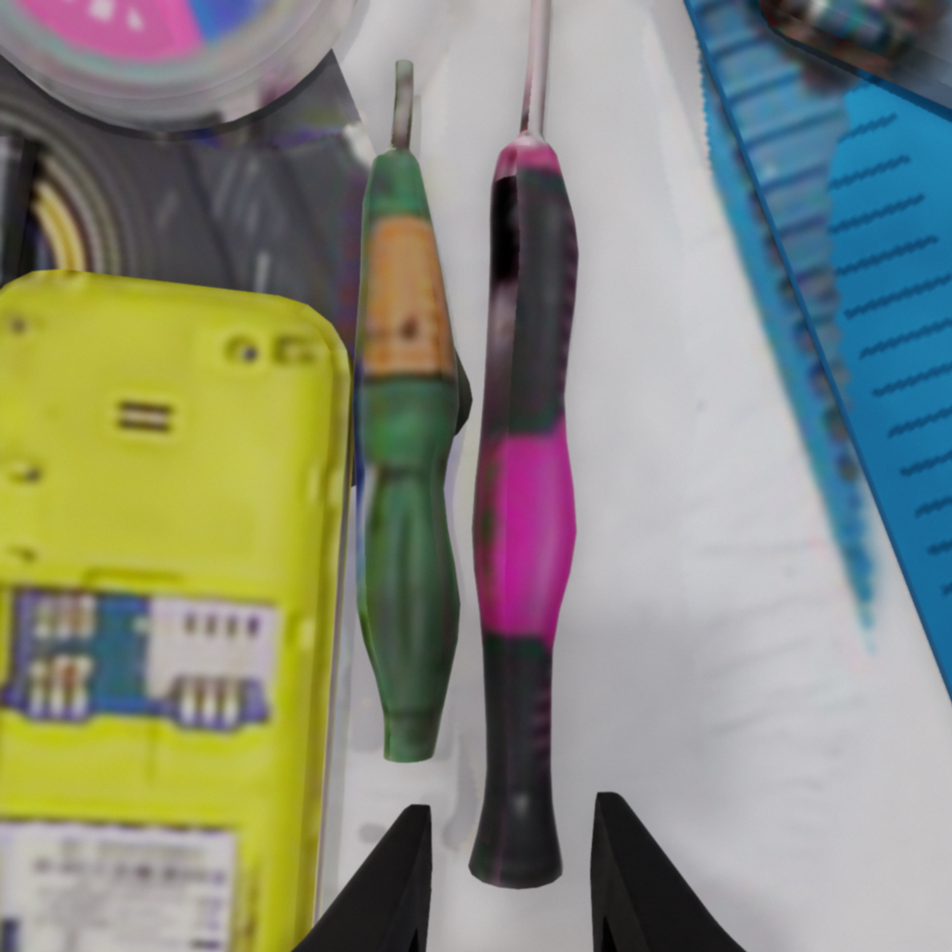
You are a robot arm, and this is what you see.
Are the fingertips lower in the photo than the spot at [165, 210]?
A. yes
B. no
A

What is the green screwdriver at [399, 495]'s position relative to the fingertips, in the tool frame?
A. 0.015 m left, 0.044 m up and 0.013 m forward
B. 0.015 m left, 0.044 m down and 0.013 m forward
A

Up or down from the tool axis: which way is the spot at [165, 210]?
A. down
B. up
B

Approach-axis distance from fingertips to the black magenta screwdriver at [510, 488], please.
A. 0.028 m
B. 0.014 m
B

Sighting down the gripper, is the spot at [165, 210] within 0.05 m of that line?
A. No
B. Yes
A

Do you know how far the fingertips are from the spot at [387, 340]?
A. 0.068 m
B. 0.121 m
A

